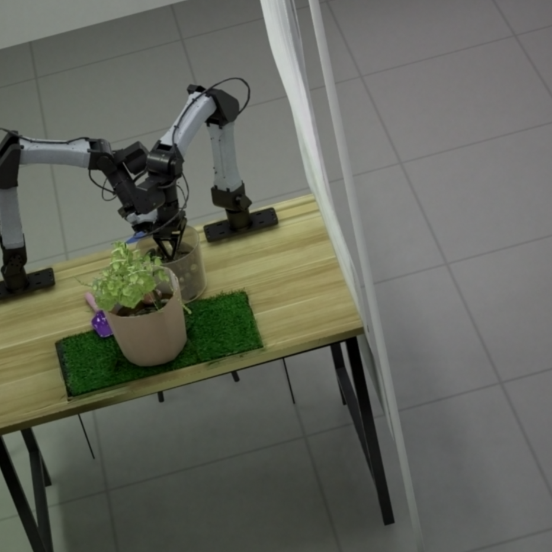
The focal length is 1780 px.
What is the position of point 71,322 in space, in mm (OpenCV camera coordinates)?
(-533, 121, 4661)

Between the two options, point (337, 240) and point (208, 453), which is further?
point (208, 453)

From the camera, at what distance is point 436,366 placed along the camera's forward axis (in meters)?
5.371

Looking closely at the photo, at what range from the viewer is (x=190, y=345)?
4488 millimetres

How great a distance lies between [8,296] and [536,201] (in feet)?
6.453

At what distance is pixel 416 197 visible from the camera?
19.806 feet

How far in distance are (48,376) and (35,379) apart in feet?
0.116

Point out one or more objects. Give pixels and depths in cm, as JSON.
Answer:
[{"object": "green artificial grass mat", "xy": [84, 372], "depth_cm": 448.3}]

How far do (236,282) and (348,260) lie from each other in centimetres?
44.4

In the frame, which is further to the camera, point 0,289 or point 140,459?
point 140,459

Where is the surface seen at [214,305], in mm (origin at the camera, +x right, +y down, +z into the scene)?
(-158, 77, 4592)

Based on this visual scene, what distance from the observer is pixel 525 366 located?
5.298 meters

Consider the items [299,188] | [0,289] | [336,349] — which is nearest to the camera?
[0,289]

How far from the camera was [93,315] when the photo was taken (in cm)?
466.5

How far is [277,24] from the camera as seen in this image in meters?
4.278

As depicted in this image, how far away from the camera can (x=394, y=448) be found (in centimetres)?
513.5

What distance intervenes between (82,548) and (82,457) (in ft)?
1.219

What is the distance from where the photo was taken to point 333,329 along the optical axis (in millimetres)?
4442
